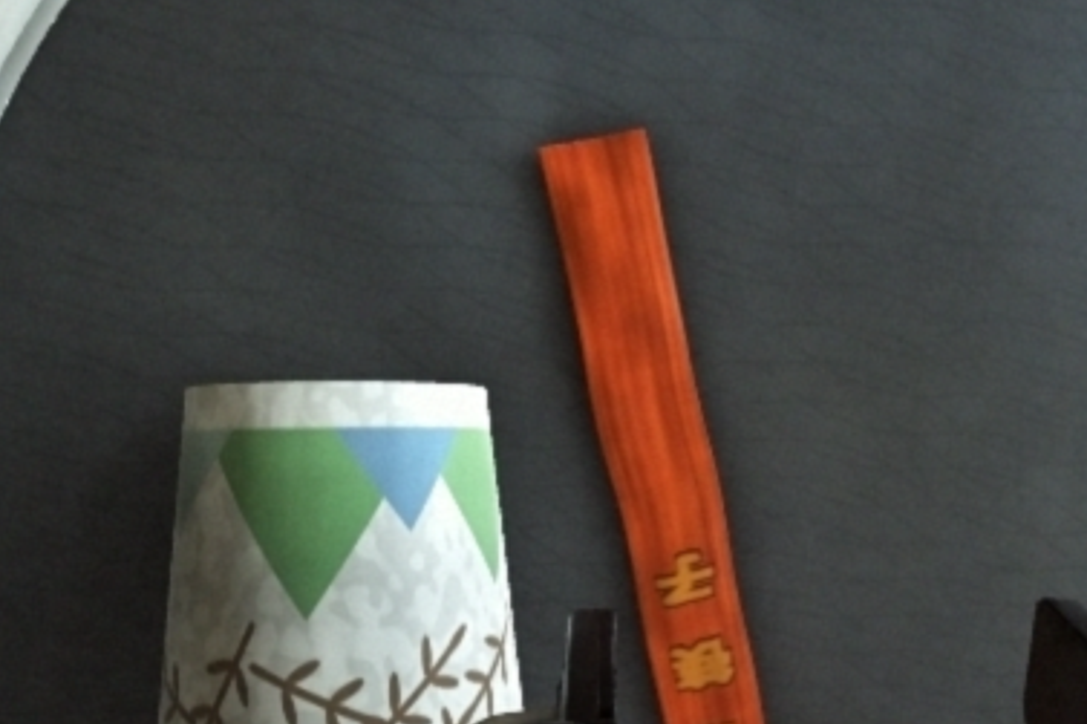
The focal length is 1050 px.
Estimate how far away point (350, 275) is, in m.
0.250
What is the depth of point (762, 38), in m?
0.260
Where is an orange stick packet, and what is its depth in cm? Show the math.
Position in the image: (664, 462)
Opposite edges: (623, 526), (723, 506)
Apparent span = sqrt((723 - 623)^2 + (526 - 506)^2) = 102 px
Real span: about 2.6 cm
Depth = focal length * real span / apparent span = 1050 * 2.6 / 102 = 26.8 cm
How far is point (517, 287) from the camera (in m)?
0.258
